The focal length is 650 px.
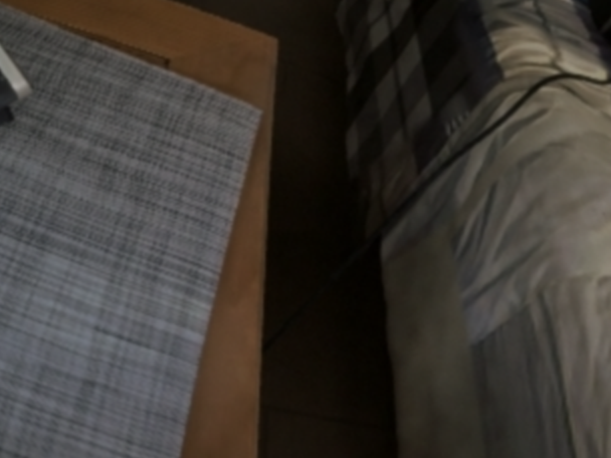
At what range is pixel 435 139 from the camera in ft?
2.92

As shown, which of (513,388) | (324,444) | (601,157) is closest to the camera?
(513,388)

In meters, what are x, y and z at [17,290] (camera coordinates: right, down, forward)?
(-0.142, 0.031, 0.301)

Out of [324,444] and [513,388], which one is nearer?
[513,388]

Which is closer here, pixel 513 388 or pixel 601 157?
pixel 513 388

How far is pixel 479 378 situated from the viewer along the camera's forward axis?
0.68 meters

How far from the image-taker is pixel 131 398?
0.29 meters

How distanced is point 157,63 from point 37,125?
0.12 metres

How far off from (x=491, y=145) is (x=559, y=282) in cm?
23.2

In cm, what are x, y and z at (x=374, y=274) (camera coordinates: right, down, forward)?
(13.7, 9.0, 129.2)

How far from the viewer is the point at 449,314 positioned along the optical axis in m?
0.76

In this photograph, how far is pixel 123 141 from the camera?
0.39m

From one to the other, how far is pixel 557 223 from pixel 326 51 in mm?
1180

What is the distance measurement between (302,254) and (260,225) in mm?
845

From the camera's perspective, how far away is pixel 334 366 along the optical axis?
1.12m

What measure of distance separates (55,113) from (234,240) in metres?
0.14

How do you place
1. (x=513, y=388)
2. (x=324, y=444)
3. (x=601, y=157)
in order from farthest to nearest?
(x=324, y=444)
(x=601, y=157)
(x=513, y=388)

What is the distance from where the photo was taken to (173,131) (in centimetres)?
40.9

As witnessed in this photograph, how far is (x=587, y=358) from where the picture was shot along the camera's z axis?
0.54 m

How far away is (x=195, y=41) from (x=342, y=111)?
111.7 cm

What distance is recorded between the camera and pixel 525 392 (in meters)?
0.59

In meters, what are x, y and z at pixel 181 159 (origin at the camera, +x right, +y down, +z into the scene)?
(-0.077, -0.042, 0.398)
